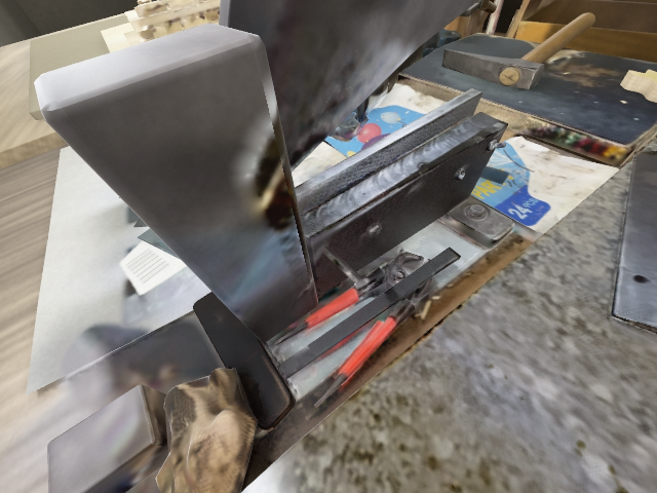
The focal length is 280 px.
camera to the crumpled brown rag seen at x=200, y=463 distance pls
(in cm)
~14.9 cm
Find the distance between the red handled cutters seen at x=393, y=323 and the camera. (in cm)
~22.2 cm
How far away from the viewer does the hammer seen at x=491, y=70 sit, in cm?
~40.6 cm
